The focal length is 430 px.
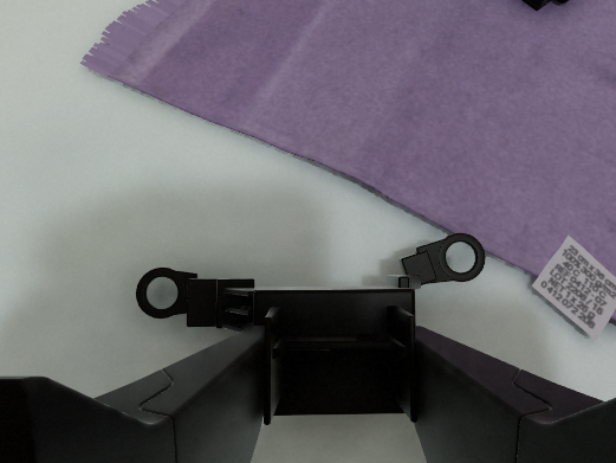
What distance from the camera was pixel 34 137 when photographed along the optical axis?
0.638 ft

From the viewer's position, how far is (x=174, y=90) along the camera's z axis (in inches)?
7.78

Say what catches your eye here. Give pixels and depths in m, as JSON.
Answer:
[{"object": "small black bracket", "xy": [342, 345], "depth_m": 0.098}]

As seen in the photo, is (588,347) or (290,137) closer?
(588,347)

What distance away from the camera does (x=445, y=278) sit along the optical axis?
137 mm

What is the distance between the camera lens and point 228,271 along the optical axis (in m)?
0.168

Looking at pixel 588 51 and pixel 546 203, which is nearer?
pixel 546 203

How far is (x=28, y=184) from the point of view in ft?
0.610

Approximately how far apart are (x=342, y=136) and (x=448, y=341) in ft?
0.390

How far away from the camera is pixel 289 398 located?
10.8cm

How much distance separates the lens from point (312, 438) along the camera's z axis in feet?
0.478

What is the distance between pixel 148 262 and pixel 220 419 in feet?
0.380

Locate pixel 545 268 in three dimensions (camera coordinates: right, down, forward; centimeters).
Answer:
(8.9, 1.4, 15.9)

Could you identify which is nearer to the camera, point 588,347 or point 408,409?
point 408,409

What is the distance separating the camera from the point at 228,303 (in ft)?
0.423

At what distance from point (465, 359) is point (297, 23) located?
189 mm

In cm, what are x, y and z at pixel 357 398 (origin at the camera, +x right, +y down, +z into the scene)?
(1.2, 4.2, 10.8)

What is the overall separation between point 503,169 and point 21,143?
20.7cm
